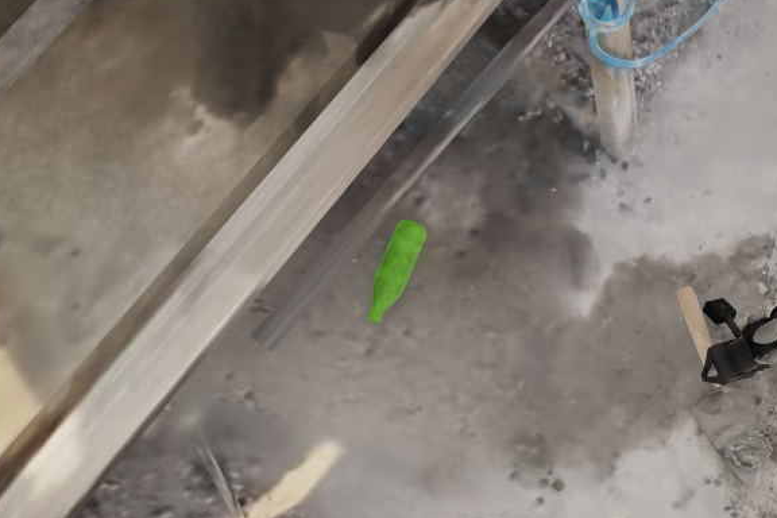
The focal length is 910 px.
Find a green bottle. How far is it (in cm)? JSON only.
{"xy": [401, 261], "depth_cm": 183.9}
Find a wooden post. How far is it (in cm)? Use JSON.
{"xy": [606, 81], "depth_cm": 162.1}
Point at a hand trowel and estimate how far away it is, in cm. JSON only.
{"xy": [718, 416], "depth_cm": 165.6}
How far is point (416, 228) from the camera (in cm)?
185.7
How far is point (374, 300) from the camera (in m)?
1.84
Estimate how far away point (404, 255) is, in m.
1.84
